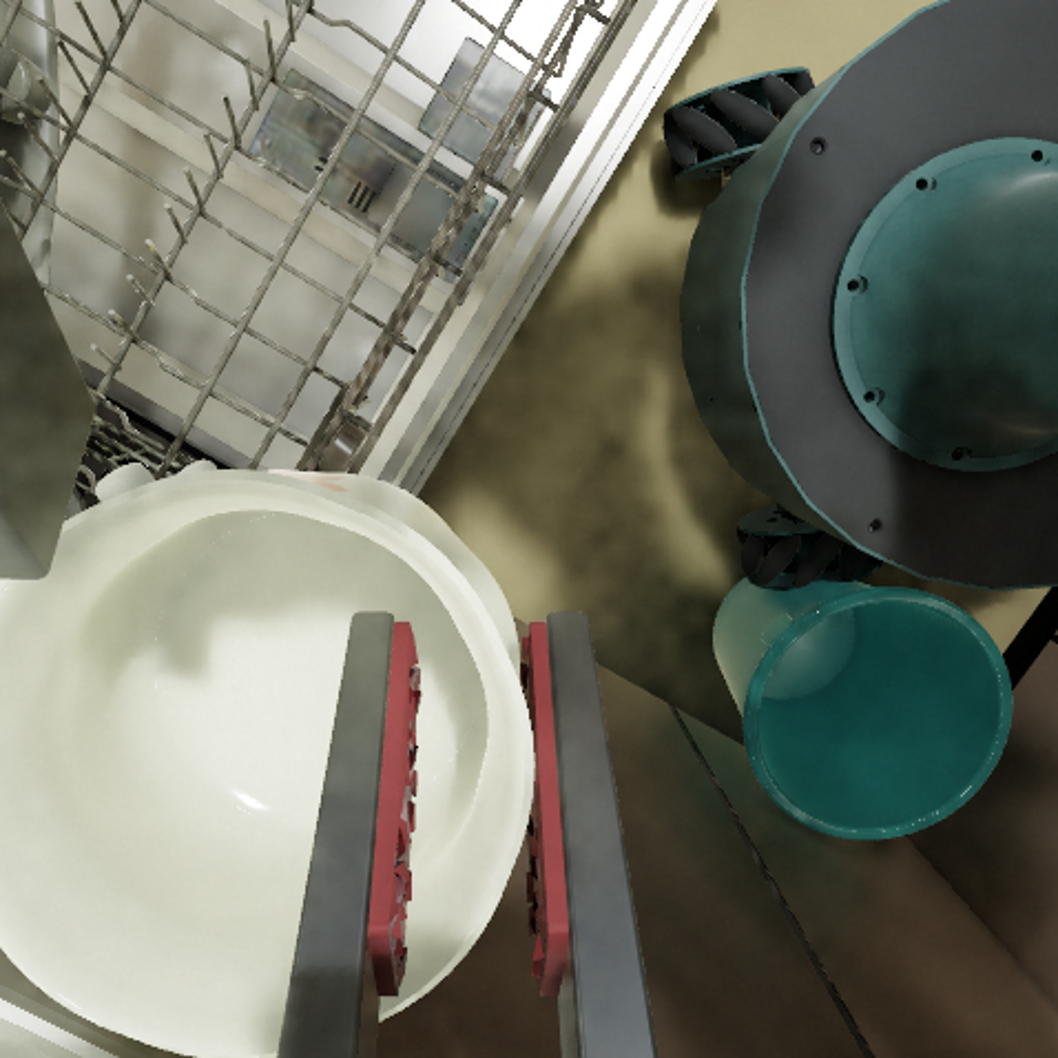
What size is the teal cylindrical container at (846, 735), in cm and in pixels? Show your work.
Physical size ≈ 23.9 cm
Edge pixels: (737, 708), (1011, 713)
Size in the image = √((1011 − 737)² + (713 − 708)²) = 274 px
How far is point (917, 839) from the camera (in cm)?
97.8
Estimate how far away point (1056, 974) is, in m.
0.754
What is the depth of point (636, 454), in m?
0.989
